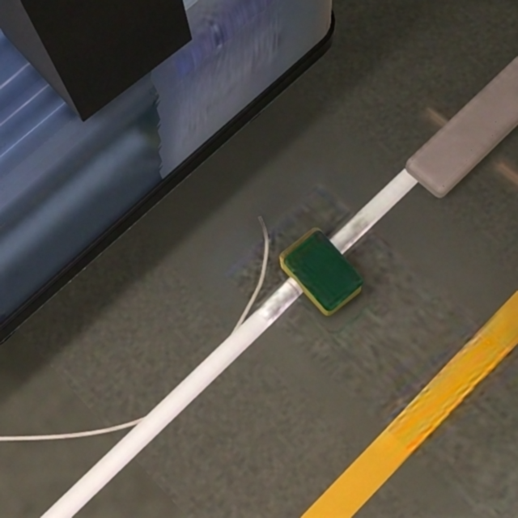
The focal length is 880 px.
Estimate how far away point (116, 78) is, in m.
0.859
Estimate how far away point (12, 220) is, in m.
0.899
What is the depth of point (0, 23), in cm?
88.3
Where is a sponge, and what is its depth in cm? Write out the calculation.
Pixel: (306, 259)
Edges: (295, 242), (347, 301)
Span in pixels = √((347 − 295)² + (301 − 242)²) = 79 px
Physical span ≈ 10.7 cm
Depth = focal length × physical span / span in pixels = 880 × 10.7 / 79 = 119.2 cm
